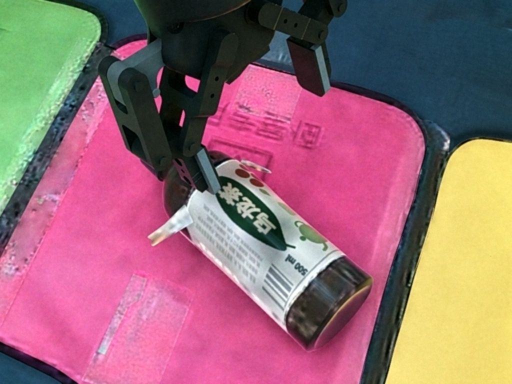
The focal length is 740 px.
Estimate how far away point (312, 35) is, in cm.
41.0
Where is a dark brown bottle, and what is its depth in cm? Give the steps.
Location: (252, 215)
Edges: (160, 173), (358, 309)
Size in pixels = sqrt((358 - 160)^2 + (309 - 173)^2) = 240 px
Actual size ≈ 16.9 cm
Depth = focal length * actual size / size in pixels = 740 * 16.9 / 240 = 52.1 cm
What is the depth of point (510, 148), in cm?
58.0
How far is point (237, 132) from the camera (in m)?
0.599
